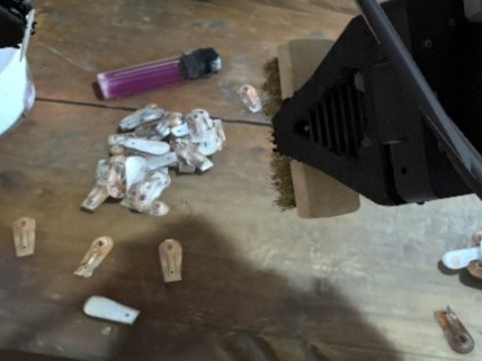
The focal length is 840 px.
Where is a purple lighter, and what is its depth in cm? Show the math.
Location: (198, 65)
Opposite edges: (100, 87), (219, 56)
Size in the image = √((219 - 100)² + (87 - 56)²) = 123 px
Real size ≈ 7.9 cm
Distance from the camera = focal length · real size / size in the image = 840 · 7.9 / 123 = 54.0 cm
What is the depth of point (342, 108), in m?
0.317
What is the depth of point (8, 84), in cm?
50.1
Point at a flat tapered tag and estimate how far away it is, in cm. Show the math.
Location: (96, 303)
Opposite edges: (84, 303), (137, 316)
Size in the image = √((137 - 84)² + (316 - 303)²) = 55 px
Real size ≈ 2.8 cm
Distance from the camera = focal length · real size / size in the image = 840 · 2.8 / 55 = 42.8 cm
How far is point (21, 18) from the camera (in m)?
0.393
